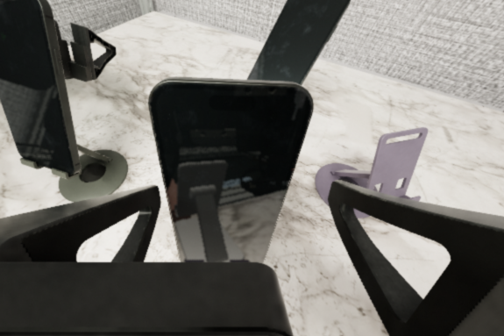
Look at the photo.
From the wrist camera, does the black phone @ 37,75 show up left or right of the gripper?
left
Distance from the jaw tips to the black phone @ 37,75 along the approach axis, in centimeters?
7.5 centimeters
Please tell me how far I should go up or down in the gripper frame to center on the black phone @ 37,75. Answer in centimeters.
up 6.5 centimeters
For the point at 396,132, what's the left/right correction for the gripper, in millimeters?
right 149 millimeters
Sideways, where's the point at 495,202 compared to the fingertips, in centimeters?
right 36.7 centimeters
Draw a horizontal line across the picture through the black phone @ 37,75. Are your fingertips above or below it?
below
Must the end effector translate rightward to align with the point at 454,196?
yes
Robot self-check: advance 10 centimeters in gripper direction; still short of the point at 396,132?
no
